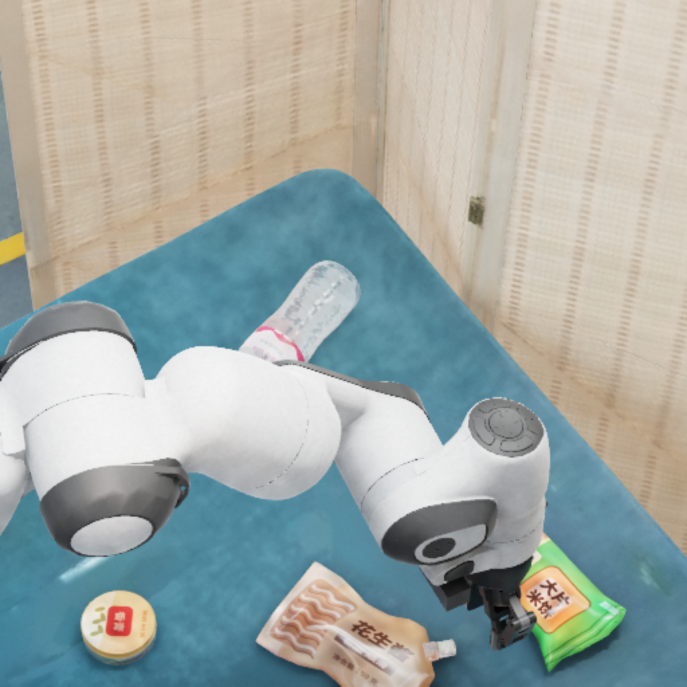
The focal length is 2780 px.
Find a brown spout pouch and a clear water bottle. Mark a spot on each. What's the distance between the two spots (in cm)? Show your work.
Brown spout pouch: at (383, 651), depth ≈ 283.8 cm
Clear water bottle: at (295, 324), depth ≈ 303.6 cm
Offset across the image ≈ 34.9 cm
Depth offset = 303.6 − 283.8 = 19.8 cm
Straight-line distance = √(offset across the image² + depth offset²) = √(34.9² + 19.8²) = 40.1 cm
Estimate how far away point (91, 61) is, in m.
3.479
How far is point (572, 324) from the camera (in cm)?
317.2
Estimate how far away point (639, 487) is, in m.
3.375
